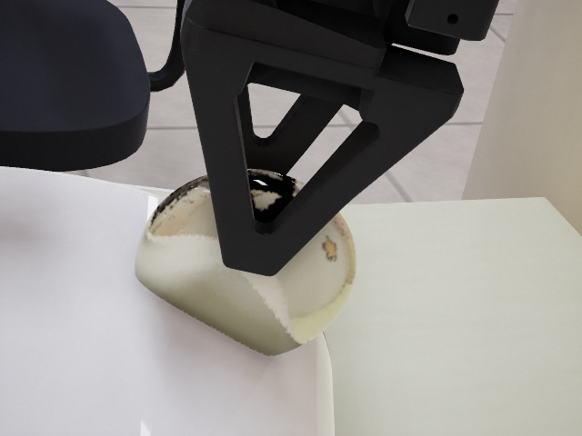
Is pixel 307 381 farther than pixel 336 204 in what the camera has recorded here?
Yes

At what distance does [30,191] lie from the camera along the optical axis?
1.341ft

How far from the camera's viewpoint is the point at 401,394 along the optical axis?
2.408ft

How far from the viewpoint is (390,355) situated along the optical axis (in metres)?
0.764

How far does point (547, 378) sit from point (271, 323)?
1.401 feet

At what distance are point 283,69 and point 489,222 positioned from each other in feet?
2.075

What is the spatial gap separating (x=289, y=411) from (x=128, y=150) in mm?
1206

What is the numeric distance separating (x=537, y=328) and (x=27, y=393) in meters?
0.537

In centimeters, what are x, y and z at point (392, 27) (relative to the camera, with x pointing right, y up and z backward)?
(2.4, 4.6, -31.2)

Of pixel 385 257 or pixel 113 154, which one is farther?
pixel 113 154

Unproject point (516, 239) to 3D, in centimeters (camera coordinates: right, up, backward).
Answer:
(15.8, -1.5, -90.7)

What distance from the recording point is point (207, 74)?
0.981ft

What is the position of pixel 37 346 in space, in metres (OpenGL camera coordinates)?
(-0.067, -0.034, -0.343)

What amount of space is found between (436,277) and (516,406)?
0.426ft

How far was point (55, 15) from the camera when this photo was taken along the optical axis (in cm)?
176.0

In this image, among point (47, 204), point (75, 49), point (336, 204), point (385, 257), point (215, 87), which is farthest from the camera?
point (75, 49)

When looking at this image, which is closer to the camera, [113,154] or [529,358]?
[529,358]

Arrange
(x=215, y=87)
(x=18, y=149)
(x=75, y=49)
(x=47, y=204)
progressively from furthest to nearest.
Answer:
(x=75, y=49) → (x=18, y=149) → (x=47, y=204) → (x=215, y=87)

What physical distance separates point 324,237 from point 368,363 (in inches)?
15.57

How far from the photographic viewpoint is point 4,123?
1.478m

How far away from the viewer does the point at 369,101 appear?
0.994ft

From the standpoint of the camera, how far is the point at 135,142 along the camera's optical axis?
5.167ft

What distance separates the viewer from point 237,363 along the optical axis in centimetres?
37.7
